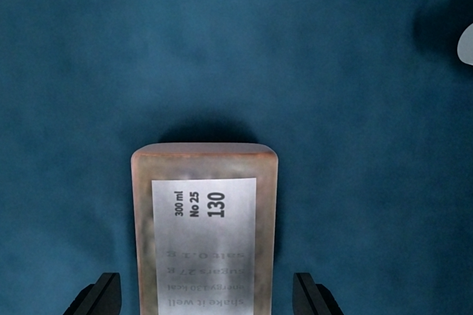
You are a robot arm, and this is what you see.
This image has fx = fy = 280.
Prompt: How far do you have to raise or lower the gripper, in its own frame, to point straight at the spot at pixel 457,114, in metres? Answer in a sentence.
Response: Go 0.085 meters up.

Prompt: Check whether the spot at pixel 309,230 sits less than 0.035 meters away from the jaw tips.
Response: No.

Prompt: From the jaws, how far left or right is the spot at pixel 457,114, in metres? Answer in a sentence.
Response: It's 0.131 meters right.

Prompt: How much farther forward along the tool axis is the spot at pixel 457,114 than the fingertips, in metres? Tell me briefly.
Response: Still 0.017 meters.

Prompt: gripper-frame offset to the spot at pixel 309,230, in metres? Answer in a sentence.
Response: It's 0.057 meters right, 0.021 meters up and 0.017 meters forward in the gripper's frame.

